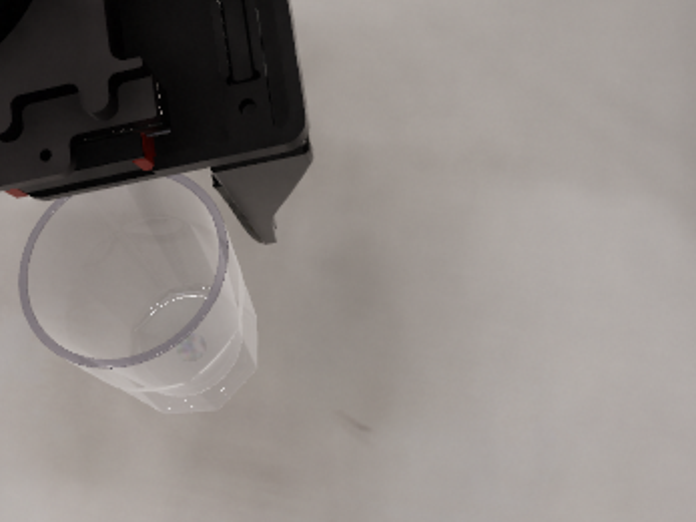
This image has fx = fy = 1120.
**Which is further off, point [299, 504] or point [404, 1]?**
Point [404, 1].

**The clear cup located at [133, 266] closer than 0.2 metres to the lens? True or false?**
False.

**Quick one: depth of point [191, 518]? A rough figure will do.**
0.36 metres.

